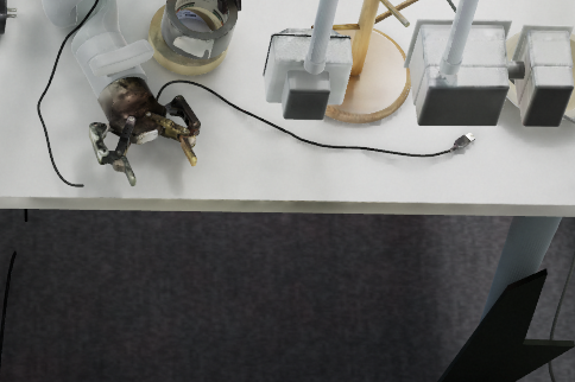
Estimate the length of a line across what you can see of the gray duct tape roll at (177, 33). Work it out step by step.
Real span ≈ 10.1 cm
Edge pixels: (164, 10), (232, 32)
Span in the image = √((232 − 164)² + (32 − 10)²) = 71 px
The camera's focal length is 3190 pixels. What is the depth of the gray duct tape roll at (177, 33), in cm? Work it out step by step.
Distance = focal length × real span / span in the image = 3190 × 10.1 / 71 = 453.8 cm
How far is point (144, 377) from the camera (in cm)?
511.2
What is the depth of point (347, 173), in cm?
448.2
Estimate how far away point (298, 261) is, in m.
5.252
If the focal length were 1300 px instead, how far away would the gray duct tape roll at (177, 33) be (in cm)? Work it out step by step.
Distance = focal length × real span / span in the image = 1300 × 10.1 / 71 = 184.9 cm
